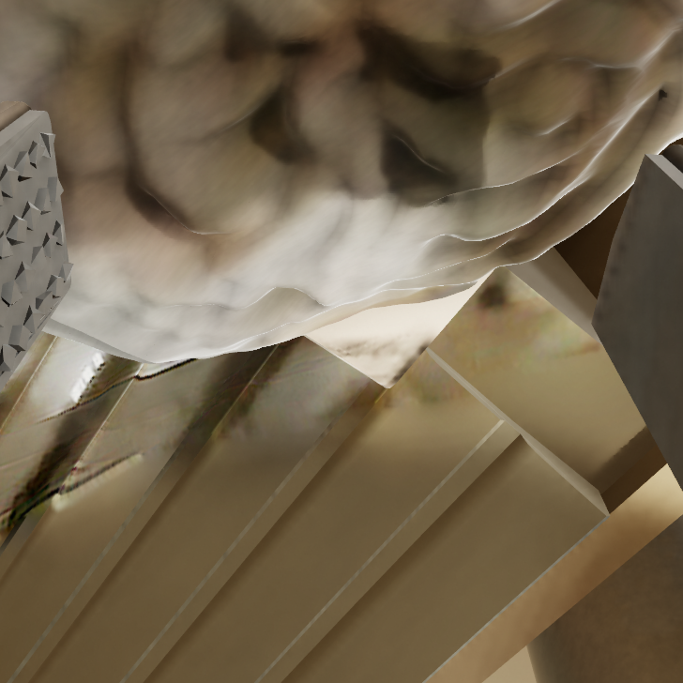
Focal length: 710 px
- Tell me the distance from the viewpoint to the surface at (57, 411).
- That's 25.8 cm.
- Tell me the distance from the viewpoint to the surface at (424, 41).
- That's 10.8 cm.
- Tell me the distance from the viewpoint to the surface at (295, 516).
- That's 23.0 cm.
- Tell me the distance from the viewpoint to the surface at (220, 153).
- That's 11.8 cm.
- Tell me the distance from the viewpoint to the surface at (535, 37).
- That's 11.0 cm.
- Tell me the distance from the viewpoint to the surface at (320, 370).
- That's 21.9 cm.
